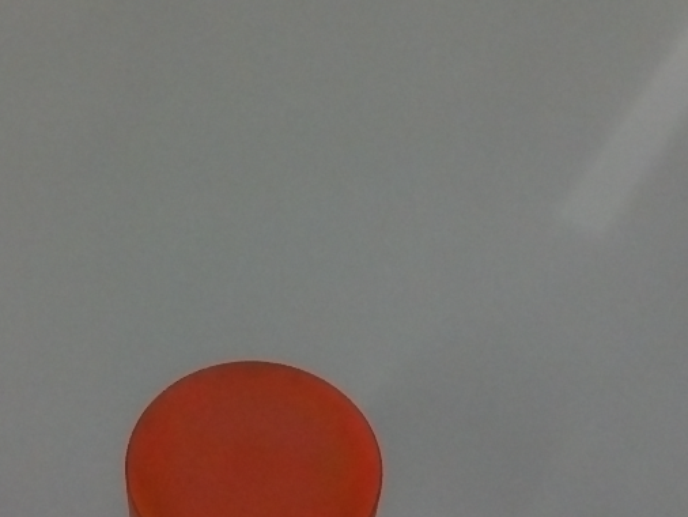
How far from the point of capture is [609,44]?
0.43 m

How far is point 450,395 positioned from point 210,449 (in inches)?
4.88

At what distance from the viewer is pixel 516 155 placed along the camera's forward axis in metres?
0.39

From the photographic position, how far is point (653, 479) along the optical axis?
31.1cm

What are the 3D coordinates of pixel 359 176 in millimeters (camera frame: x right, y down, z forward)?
(5, -25, 377)

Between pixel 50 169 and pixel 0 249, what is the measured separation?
0.04m

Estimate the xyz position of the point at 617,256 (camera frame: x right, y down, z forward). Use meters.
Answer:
(0.079, 0.000, 0.362)

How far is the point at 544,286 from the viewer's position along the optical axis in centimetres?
35.2

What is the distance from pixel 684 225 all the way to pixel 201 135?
14.9 centimetres

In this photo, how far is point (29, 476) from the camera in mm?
294

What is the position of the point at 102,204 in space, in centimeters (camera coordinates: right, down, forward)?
(-7.3, -1.6, 36.0)

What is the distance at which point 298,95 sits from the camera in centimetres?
40.0

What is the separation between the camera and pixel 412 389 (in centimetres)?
32.3

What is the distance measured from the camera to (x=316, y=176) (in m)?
0.38

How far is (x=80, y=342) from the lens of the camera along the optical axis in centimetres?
32.4

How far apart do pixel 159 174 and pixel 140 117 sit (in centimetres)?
2.7
